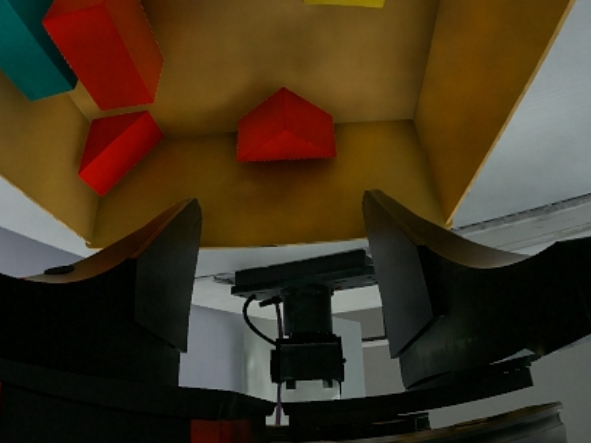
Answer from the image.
jaw tips to the red triangular block at column 296, row 132 forward along the approach axis - 31 mm
sideways offset of the red rectangular block at column 112, row 73 from fingertips - 60 mm left
the surface at column 434, row 61 offset from the jaw tips along pointing direction - 45 mm
